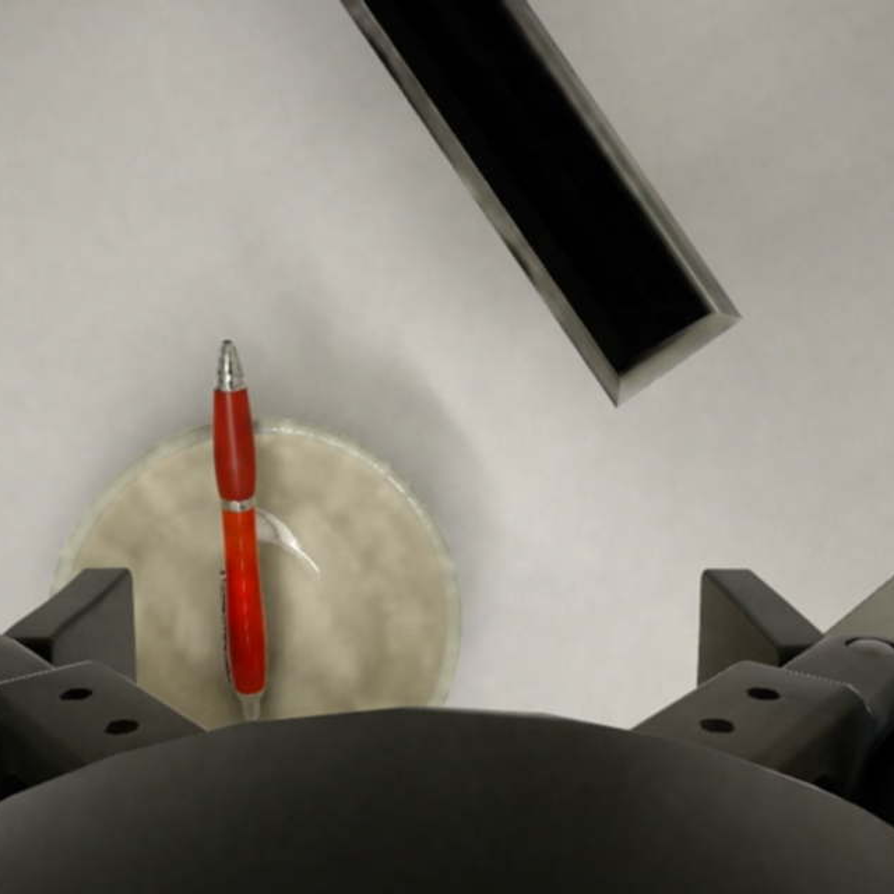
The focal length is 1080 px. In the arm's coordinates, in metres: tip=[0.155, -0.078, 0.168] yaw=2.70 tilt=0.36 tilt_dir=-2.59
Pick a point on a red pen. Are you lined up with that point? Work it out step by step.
Red pen: at (238, 467)
Spot straight below the gripper: (292, 609)
Offset right in the picture ≈ -0.023 m
Offset up in the picture ≈ 0.044 m
Picture right, in the arm's axes = (cos(yaw), sin(yaw)) = (cos(2.70), sin(2.70)) = (-0.904, 0.427)
Picture up, in the arm's axes = (-sin(yaw), cos(yaw)) = (-0.427, -0.904)
Move = offset right × picture right + offset up × picture up = -0.023 × (-0.904, 0.427) + 0.044 × (-0.427, -0.904) = (0.002, -0.050) m
Target = tip + move = (0.155, -0.078) + (0.002, -0.050) = (0.157, -0.128) m
Distance to move = √(0.002² + (-0.050)²) = 0.050 m
Lined up (within 0.02 m)? 0.050 ≥ 0.02, so no
